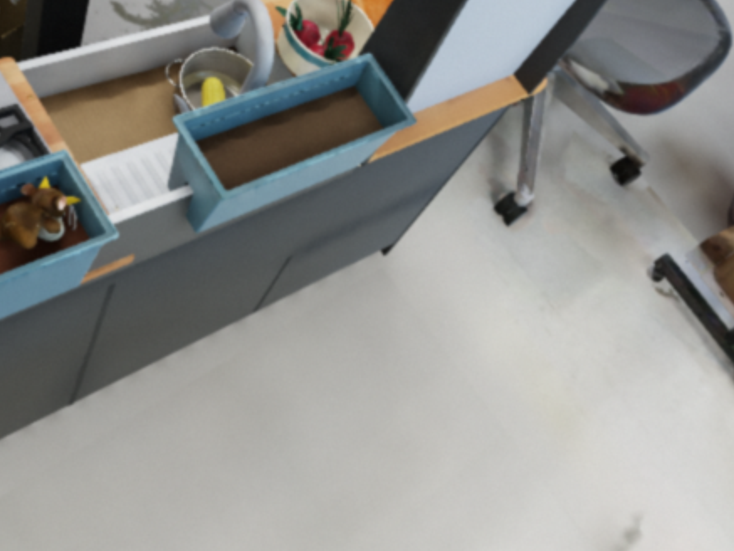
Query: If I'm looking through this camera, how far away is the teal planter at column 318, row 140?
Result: 3.3 feet
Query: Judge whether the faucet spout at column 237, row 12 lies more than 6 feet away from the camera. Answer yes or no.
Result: no
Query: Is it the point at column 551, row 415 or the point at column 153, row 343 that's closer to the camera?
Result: the point at column 153, row 343
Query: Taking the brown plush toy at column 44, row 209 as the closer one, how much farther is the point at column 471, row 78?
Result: 1.5 feet
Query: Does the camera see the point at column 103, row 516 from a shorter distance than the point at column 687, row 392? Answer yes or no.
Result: yes
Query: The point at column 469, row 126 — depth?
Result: 4.5 feet
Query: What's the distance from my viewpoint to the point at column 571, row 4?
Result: 4.0 feet
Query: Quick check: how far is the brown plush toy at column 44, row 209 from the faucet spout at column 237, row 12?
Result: 1.0 feet
